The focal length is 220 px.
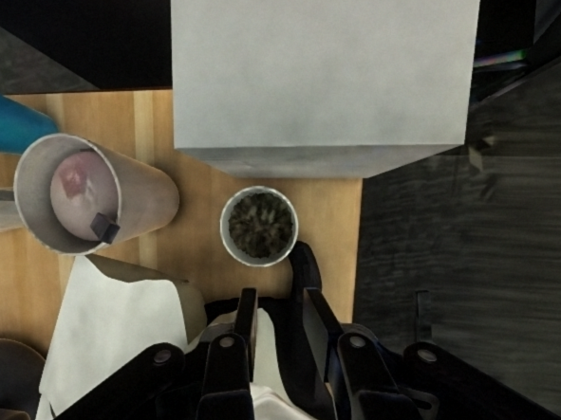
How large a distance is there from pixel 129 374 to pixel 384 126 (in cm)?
14.8

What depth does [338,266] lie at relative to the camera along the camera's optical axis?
0.282 m

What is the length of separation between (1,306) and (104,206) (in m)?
0.346

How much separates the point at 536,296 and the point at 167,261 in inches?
70.51

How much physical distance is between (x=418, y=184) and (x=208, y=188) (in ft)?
4.190

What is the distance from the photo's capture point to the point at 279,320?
0.858 ft

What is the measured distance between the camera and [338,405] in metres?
0.071

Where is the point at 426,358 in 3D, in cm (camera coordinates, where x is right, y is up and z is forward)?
(4.2, -4.4, 6.5)

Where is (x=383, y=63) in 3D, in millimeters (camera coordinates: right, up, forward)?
(51, 73, 128)

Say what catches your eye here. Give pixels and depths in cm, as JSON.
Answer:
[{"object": "off-white cup", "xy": [152, 205], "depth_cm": 21.6}]

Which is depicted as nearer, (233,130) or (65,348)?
(233,130)

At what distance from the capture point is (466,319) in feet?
4.130

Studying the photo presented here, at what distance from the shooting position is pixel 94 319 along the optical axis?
17.9 centimetres

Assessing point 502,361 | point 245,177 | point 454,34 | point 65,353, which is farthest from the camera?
point 502,361

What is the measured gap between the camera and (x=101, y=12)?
490 millimetres

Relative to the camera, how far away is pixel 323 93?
0.129 meters

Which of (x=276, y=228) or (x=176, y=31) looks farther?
(x=276, y=228)

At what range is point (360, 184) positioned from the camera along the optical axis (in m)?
0.281
